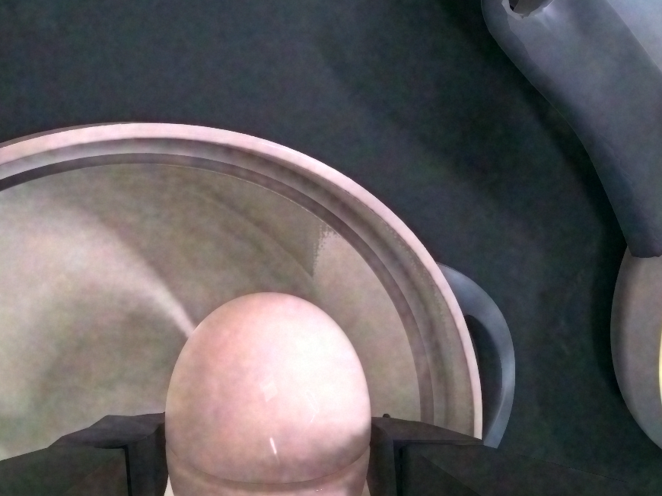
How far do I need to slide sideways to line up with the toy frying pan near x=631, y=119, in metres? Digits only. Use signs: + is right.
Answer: 0.077
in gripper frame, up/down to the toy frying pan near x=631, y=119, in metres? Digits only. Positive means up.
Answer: 0.054
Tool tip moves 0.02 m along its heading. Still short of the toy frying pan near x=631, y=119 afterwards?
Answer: Yes.
